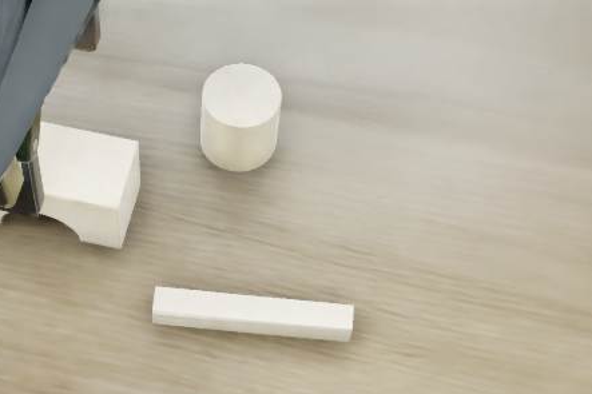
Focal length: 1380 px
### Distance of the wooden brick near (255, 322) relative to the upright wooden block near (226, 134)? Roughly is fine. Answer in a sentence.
The straight-line distance between the upright wooden block near (226, 134) and the wooden brick near (255, 322) is 0.07 meters.

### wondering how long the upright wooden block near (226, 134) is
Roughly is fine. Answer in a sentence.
Based on the photo, the length of the upright wooden block near (226, 134) is estimated at 0.04 meters.

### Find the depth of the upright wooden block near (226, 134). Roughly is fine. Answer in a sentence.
Measured from the camera, the upright wooden block near (226, 134) is 0.50 meters away.

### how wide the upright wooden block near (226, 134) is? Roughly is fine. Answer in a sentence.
A grasp on the upright wooden block near (226, 134) requires a jaw opening of about 0.03 meters.

